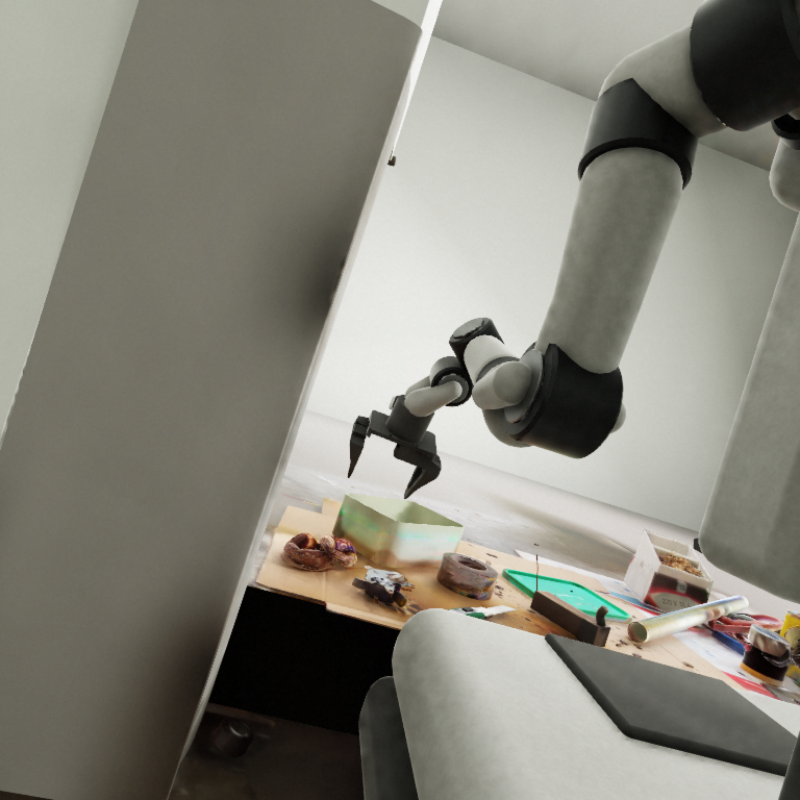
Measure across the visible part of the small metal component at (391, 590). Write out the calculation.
Real size ~ 6.1 cm
Endpoints: (366, 571), (406, 601)
Apparent size = sqrt((406 - 366)**2 + (601 - 571)**2) = 50 px
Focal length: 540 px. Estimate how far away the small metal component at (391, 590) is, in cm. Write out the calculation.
Distance from the camera = focal length * real size / apparent size = 540 * 6.1 / 50 = 65.9 cm
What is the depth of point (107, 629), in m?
0.40
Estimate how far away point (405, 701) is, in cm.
42.7
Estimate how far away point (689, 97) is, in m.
0.39
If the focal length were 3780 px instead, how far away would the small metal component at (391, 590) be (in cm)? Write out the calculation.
Distance from the camera = focal length * real size / apparent size = 3780 * 6.1 / 50 = 461.2 cm
